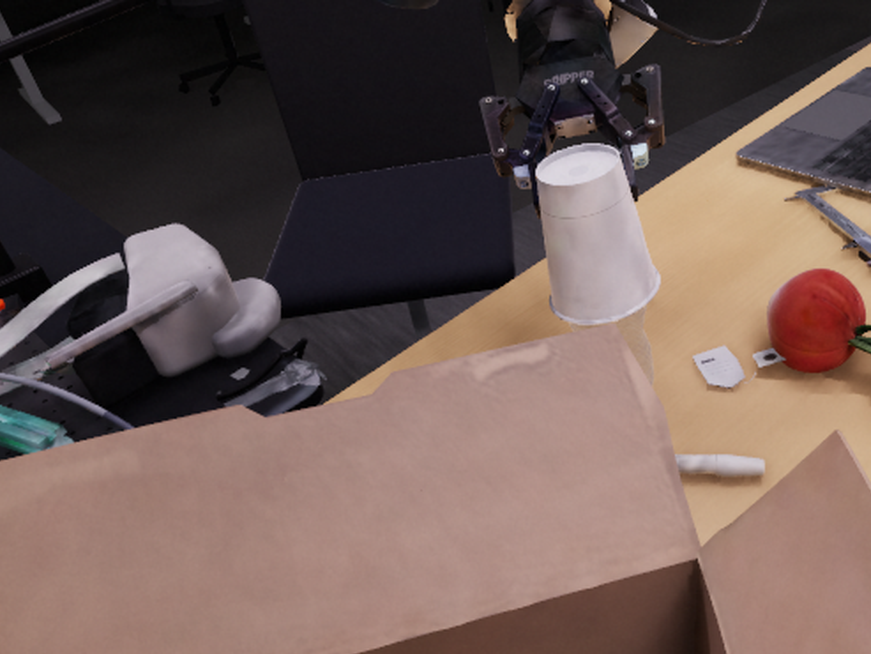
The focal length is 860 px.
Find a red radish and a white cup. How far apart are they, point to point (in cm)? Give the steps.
Red radish: at (827, 311), depth ~ 68.1 cm
White cup: at (575, 193), depth ~ 58.1 cm
Difference in the image plane ~ 21.6 cm
Depth difference = 68.1 - 58.1 = 10.0 cm
Straight-line distance = sqrt(difference in the image plane**2 + depth difference**2) = sqrt(21.6**2 + 10.0**2) = 23.8 cm
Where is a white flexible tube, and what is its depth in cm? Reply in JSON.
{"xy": [732, 465], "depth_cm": 63.1}
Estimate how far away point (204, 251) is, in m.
0.87
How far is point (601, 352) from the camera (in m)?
0.32
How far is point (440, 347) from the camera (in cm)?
81.5
